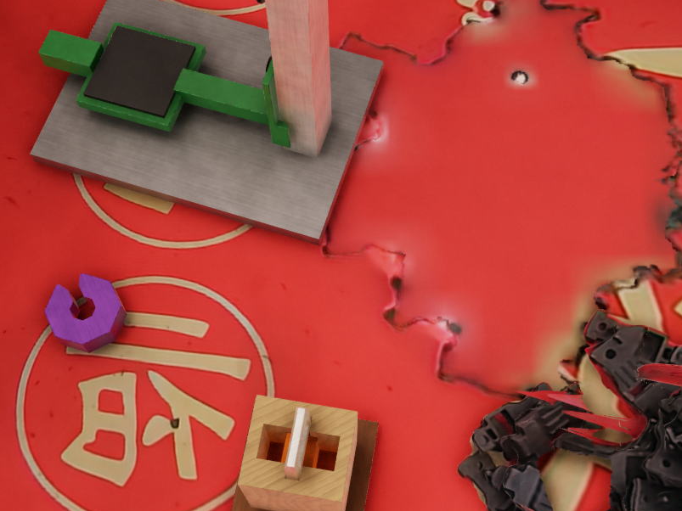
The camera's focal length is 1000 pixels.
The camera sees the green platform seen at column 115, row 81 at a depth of 607 mm.
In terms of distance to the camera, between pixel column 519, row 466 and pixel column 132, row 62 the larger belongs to pixel column 132, row 62.
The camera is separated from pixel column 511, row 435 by 536 mm.
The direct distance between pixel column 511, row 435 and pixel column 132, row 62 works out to 315 mm.
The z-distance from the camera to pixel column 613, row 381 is 557 mm.
